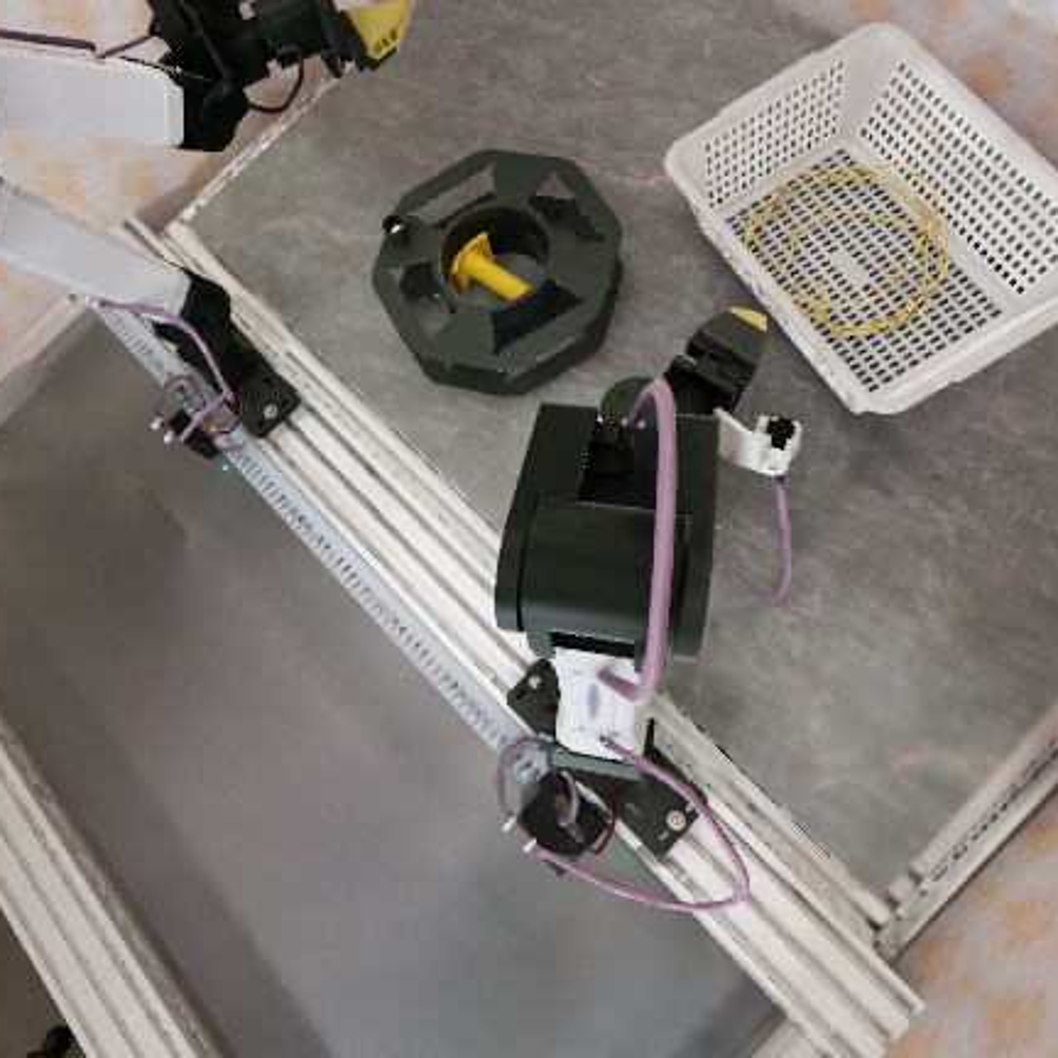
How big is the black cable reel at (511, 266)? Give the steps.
True size ≈ 25.7 cm
Edge pixels: (399, 334), (609, 208)
Size in the image = √((609 − 399)² + (334 − 208)²) = 245 px
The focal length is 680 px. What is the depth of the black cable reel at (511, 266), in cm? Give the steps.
Depth = focal length × true size / size in the image = 680 × 25.7 / 245 = 71.3 cm
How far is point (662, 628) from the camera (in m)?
0.24
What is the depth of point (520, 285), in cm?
75.2
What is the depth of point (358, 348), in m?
0.81
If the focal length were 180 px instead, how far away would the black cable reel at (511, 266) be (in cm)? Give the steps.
Depth = focal length × true size / size in the image = 180 × 25.7 / 245 = 18.9 cm
